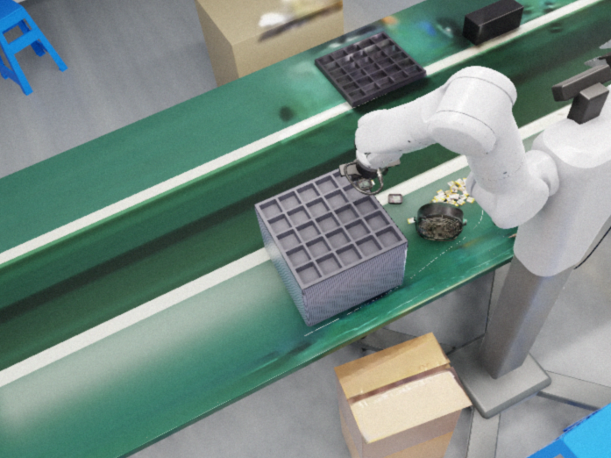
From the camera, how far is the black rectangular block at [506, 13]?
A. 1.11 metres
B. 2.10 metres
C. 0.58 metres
B

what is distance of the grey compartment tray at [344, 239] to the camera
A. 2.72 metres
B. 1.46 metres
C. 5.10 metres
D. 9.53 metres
B

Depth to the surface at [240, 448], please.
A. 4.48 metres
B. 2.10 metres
B

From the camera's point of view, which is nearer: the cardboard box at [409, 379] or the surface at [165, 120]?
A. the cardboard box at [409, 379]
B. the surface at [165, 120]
A

